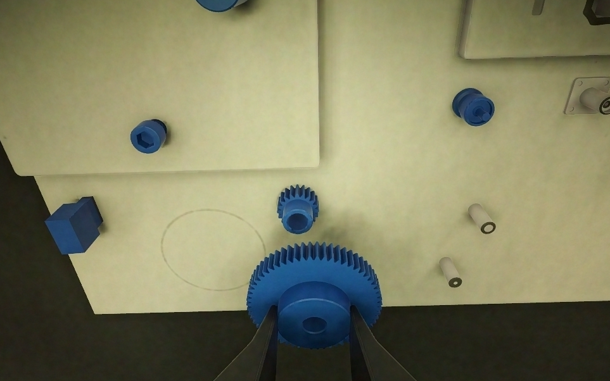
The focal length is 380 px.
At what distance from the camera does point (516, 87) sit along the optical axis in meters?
0.182

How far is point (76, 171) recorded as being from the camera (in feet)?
0.620

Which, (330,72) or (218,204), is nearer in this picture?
(330,72)

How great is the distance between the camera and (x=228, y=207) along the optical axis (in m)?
0.215

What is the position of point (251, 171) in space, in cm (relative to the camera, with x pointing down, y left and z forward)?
(-1.0, 2.8, 20.4)

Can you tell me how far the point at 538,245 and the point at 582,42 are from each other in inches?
4.67

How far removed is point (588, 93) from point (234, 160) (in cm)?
17.0

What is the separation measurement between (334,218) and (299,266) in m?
0.062

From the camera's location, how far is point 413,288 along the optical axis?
246 millimetres

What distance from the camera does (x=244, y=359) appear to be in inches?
5.21

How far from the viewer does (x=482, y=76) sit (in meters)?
0.179

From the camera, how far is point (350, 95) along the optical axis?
7.24 inches

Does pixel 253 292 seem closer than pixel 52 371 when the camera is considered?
Yes

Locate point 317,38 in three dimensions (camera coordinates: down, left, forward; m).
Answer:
(-0.063, -0.005, 0.159)

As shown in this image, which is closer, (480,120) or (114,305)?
(480,120)

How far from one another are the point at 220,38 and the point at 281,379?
0.259 m

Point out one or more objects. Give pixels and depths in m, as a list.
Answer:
- small blue fastener (152, 130): 0.163 m
- small blue gear (294, 218): 0.208 m
- blue stepped cylinder (474, 115): 0.175 m

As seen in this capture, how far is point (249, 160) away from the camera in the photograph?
0.610 feet
